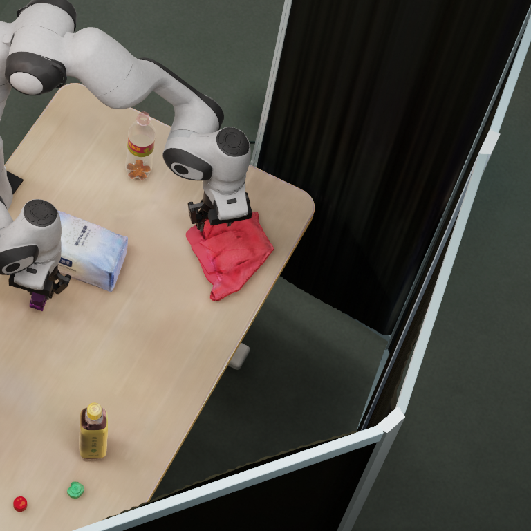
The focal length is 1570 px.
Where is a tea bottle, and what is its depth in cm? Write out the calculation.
Position in the image: (98, 444)
Edges: (79, 433), (107, 433)
Apparent size = 107 - 79 = 28 px
Real size ≈ 5.8 cm
Depth = focal length * real size / apparent size = 1570 * 5.8 / 28 = 325.2 cm
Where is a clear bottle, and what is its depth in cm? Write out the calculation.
Position in the image: (140, 159)
Edges: (127, 144), (154, 146)
Apparent size = sqrt((154 - 127)^2 + (146 - 144)^2) = 27 px
Real size ≈ 6.2 cm
Depth = focal length * real size / apparent size = 1570 * 6.2 / 27 = 360.5 cm
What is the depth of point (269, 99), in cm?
362.8
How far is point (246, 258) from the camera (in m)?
3.587
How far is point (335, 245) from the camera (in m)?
3.892
